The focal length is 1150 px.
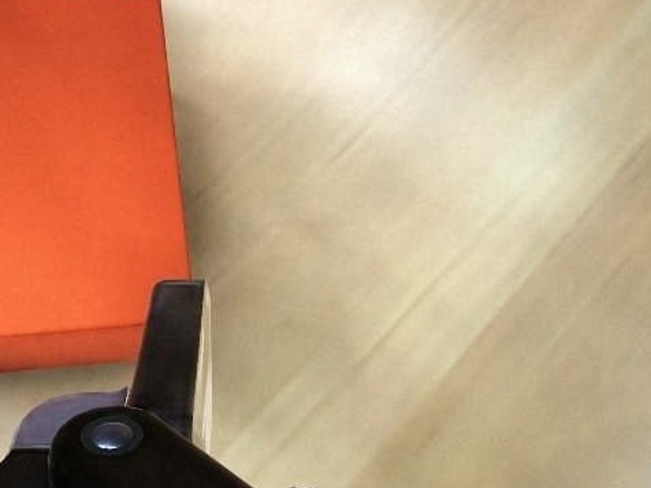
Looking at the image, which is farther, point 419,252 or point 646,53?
point 646,53

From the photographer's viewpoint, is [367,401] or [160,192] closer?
[160,192]

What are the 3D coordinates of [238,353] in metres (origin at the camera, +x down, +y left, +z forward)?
(0.026, 0.020, 0.272)

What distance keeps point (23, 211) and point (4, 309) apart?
0.067ft

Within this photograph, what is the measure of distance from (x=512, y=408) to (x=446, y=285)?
3.4cm

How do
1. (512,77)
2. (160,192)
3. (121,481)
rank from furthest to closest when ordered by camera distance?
(512,77) > (160,192) > (121,481)

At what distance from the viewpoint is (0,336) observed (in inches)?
8.68

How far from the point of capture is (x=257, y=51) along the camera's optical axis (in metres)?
0.295

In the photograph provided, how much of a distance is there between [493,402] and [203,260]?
78 millimetres

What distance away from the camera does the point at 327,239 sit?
11.23 inches

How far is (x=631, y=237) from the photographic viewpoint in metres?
0.307

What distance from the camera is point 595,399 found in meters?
0.291

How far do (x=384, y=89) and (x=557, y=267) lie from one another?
6.3 cm

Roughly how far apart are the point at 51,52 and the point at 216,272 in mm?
68

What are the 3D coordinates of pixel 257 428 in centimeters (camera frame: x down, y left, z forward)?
(4.3, 1.6, 26.8)

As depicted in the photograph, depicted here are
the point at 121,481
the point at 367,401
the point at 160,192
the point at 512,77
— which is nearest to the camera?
the point at 121,481

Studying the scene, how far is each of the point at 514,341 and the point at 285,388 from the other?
2.36 inches

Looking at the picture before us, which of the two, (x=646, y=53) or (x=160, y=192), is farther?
(x=646, y=53)

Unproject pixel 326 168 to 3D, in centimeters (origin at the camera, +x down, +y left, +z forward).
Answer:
(-1.9, 0.0, 29.1)

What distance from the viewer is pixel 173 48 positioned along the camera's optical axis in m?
0.290

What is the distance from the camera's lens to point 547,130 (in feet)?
1.016

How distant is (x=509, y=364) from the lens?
28.8 cm

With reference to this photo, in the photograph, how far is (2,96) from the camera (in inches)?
9.20
